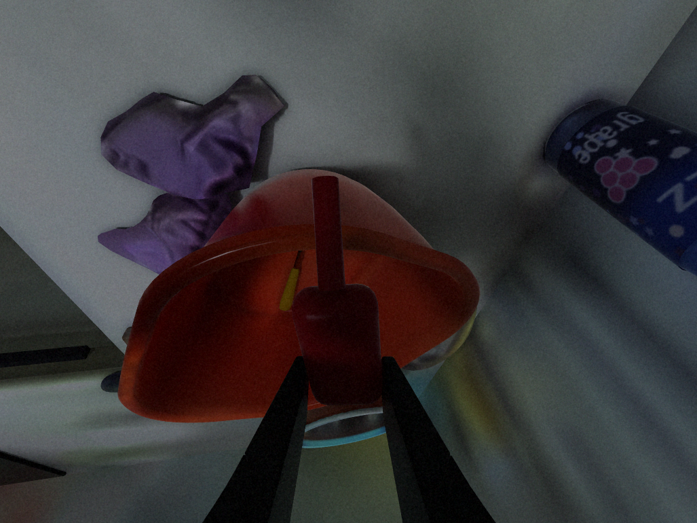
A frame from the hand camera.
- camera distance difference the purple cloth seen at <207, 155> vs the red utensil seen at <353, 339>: 4 inches.
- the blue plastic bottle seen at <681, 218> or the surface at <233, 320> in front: The blue plastic bottle seen at <681, 218>.
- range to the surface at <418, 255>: 6 inches.
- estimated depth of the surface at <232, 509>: 3 inches.
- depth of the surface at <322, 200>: 3 inches.
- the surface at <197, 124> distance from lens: 8 inches.
